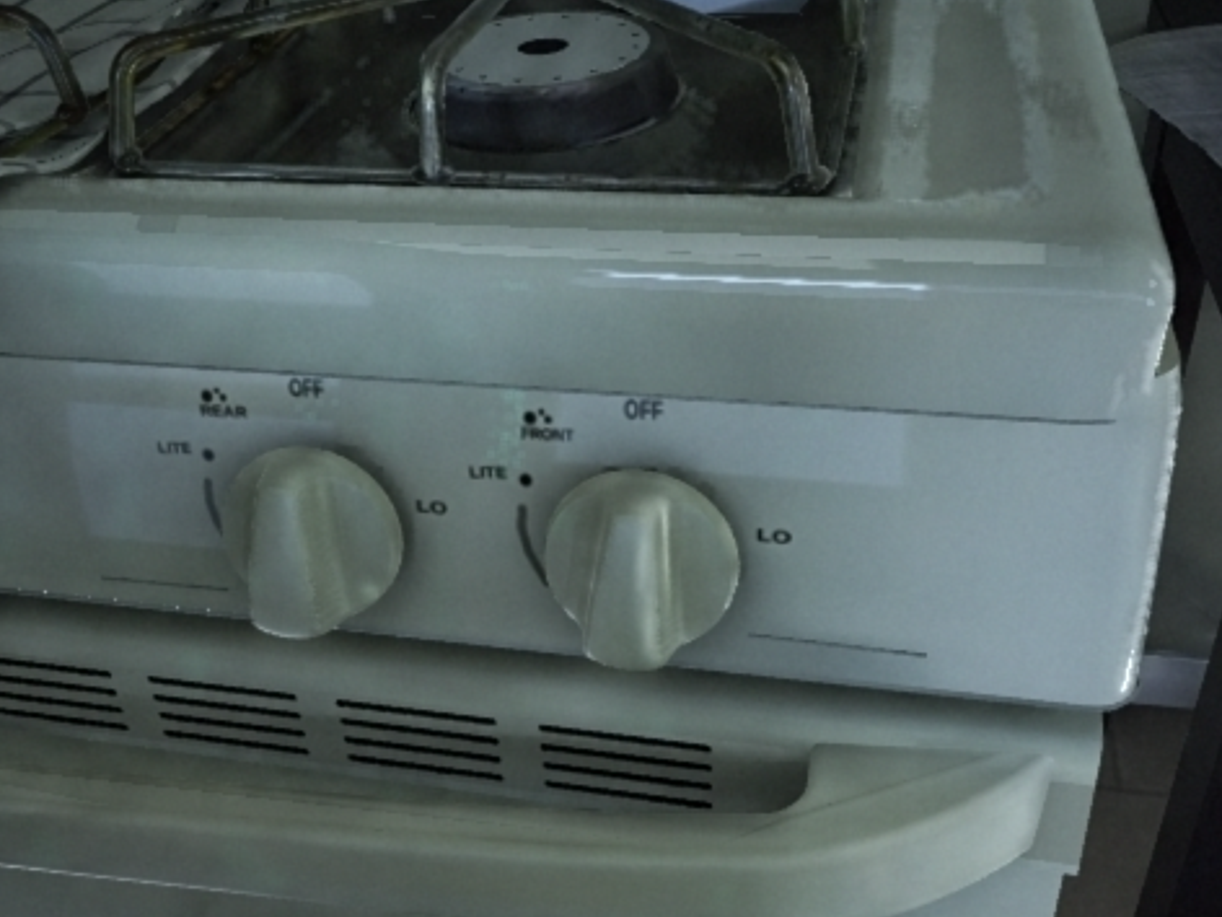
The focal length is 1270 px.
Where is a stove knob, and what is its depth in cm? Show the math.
Pixel: (643, 550)
Endpoints: (597, 477), (684, 642)
Span in the image = √((684 - 597)² + (642 - 477)²) = 187 px
Actual span ≈ 4.7 cm
Depth = focal length · actual span / span in the image = 1270 · 4.7 / 187 = 31.9 cm
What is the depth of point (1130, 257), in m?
0.274
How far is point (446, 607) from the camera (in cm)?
34.7
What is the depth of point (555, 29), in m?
0.449
